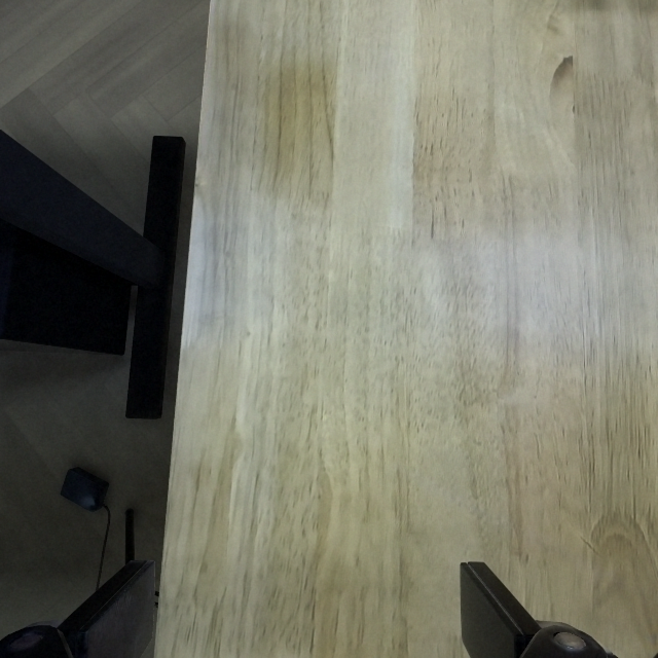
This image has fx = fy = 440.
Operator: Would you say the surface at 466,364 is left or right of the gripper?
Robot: To bring the tool in line with the surface at 466,364, nudge it right.
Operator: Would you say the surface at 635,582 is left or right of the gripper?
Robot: To bring the tool in line with the surface at 635,582, nudge it right.
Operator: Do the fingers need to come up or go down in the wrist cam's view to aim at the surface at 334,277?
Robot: In this camera frame, the fingers aim at the surface at 334,277 once they move up.
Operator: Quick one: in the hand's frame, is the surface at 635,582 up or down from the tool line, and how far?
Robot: The gripper's vertical error to the surface at 635,582, expressed in its own frame, is 50 mm down.
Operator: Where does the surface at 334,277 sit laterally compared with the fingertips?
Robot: To be in line with the surface at 334,277, the fingertips should slide 9 mm to the right.
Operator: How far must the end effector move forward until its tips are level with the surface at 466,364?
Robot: Measured along the approach axis, the fingertips are short of the surface at 466,364 by 117 mm.
